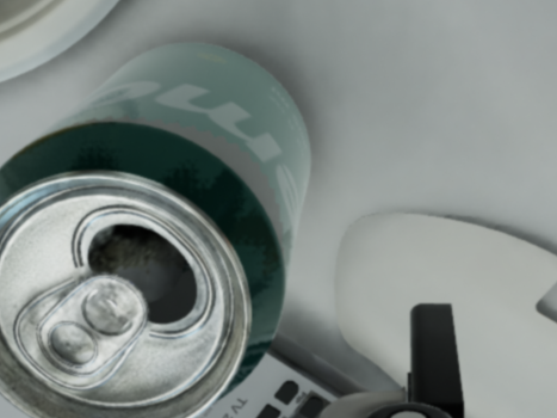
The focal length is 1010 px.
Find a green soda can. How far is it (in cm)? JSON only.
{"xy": [146, 289], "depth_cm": 19.9}
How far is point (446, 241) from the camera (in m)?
0.310
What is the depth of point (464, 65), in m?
0.296
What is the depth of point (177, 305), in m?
0.273
